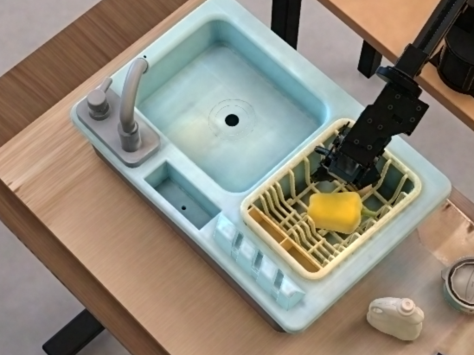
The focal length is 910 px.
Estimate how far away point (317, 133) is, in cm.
108.8
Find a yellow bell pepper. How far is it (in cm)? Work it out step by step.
Pixel: (344, 212)
Endpoints: (307, 212), (376, 212)
Size in pixels = 376 - 307 = 69 px
Actual size: about 8.0 cm
Distance from the camera = focal length * actual size / size in pixels = 910 * 8.0 / 69 = 105.5 cm
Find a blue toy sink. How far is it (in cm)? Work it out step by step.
Pixel: (214, 130)
Endpoints: (178, 235), (331, 80)
Size in pixels = sqrt((331 - 178)^2 + (235 - 80)^2) = 218 px
Actual size: about 26.7 cm
Distance from the camera = focal length * actual size / size in pixels = 910 * 26.7 / 218 = 111.5 cm
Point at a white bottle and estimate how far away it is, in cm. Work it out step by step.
Pixel: (400, 320)
Endpoints: (370, 304), (422, 326)
Size in pixels = sqrt((422 - 370)^2 + (326 - 304)^2) = 56 px
Actual size: about 6.2 cm
Distance from the camera = focal length * actual size / size in pixels = 910 * 6.2 / 56 = 100.8 cm
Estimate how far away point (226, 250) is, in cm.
103.1
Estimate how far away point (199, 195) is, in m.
1.08
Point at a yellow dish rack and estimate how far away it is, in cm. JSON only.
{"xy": [275, 233], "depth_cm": 107.8}
